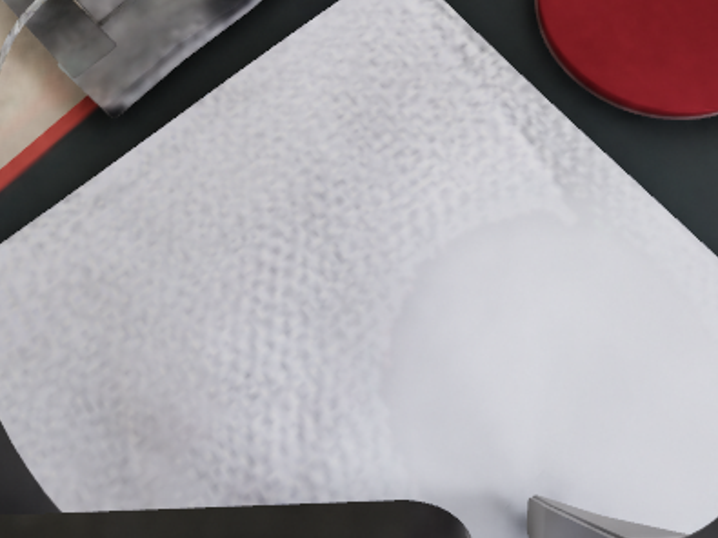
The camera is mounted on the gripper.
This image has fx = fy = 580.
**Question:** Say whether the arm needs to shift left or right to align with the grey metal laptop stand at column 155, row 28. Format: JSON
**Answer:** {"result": "left"}

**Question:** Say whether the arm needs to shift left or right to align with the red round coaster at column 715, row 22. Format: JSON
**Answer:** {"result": "right"}

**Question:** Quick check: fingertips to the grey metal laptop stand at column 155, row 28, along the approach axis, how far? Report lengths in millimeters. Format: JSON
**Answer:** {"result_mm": 90}

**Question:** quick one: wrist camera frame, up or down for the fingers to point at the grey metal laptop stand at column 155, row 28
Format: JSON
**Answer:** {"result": "up"}

